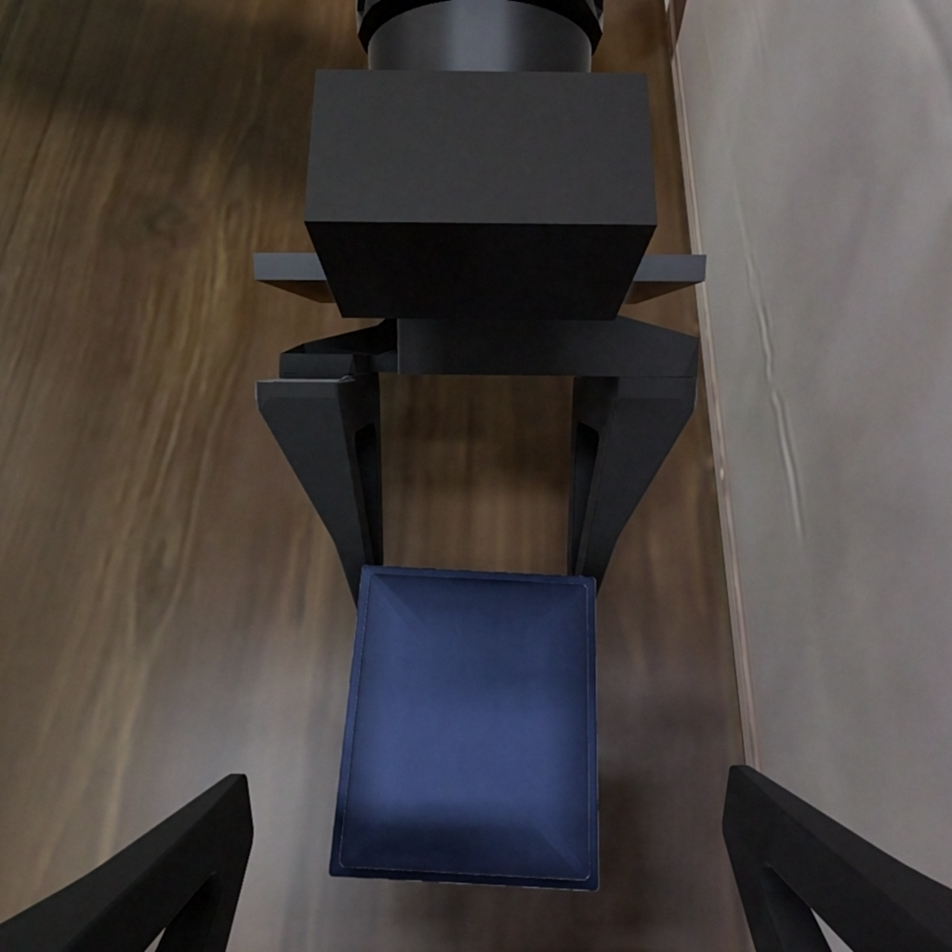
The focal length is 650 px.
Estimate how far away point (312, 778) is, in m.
0.239
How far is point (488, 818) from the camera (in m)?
0.136
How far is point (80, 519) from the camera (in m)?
0.273
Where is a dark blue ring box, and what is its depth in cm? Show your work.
Position in the image: (432, 656)
Edges: (345, 720), (596, 734)
Span in the image = sqrt((596 - 345)^2 + (734 - 720)^2) = 251 px
Actual span ≈ 5.7 cm
Distance from the camera = focal length * actual span / span in the image = 650 * 5.7 / 251 = 14.8 cm
